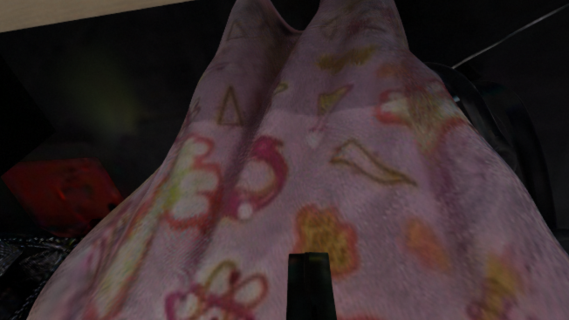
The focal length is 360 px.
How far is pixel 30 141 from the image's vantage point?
56.55 inches

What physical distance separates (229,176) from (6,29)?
0.196 metres

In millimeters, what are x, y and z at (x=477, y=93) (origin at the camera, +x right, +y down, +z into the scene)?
(280, -96, 509)

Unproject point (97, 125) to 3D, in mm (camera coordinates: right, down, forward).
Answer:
(-761, -143, 1491)

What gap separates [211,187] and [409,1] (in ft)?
3.013

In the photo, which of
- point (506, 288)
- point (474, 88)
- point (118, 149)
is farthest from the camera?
point (118, 149)

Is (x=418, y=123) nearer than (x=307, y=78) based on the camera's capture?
Yes

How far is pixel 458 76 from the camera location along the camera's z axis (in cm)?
52.7

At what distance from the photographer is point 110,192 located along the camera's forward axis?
1736mm

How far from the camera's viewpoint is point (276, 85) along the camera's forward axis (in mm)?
416

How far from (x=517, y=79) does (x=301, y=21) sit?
68.2cm

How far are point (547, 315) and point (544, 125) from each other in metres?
1.221

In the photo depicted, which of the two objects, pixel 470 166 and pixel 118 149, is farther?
pixel 118 149

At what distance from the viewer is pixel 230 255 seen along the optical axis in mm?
251

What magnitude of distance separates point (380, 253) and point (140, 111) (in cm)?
135.8

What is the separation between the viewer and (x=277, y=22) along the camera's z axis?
0.725 metres

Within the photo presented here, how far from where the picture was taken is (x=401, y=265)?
0.700 feet

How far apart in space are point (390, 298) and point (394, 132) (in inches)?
5.94

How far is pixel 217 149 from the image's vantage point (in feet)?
1.205

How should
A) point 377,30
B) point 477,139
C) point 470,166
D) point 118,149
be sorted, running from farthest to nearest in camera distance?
1. point 118,149
2. point 377,30
3. point 477,139
4. point 470,166

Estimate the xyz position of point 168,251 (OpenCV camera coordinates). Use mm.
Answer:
(-87, 69, 274)

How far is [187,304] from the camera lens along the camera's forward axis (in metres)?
0.232

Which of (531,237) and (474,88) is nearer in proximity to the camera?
(531,237)
